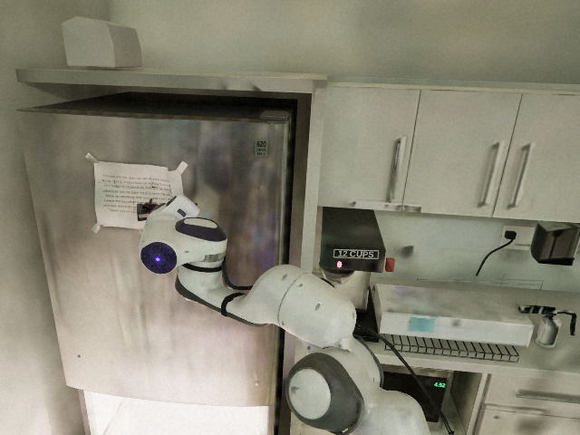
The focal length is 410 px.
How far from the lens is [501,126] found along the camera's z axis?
4.865 ft

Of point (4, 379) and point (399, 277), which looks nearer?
point (4, 379)

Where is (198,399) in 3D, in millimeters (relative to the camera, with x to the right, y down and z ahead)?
(-314, 619, 1391)

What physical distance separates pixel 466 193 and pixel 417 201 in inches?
7.05

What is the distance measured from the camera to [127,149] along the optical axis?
109.2 centimetres

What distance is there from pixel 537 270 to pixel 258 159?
63.53 inches

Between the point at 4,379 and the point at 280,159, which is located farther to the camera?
the point at 4,379

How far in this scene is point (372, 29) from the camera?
5.616ft

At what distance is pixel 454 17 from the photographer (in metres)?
1.674

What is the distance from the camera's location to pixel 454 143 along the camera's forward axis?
1.516m

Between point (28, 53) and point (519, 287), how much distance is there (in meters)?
2.277

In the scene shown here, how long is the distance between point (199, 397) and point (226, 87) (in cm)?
101.9

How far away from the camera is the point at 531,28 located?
1668mm

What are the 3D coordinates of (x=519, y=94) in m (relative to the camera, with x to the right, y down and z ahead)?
(0.788, -0.422, 1.442)

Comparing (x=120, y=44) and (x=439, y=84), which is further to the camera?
(x=439, y=84)

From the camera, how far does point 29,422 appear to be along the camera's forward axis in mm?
1437

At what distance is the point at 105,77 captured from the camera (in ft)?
4.037
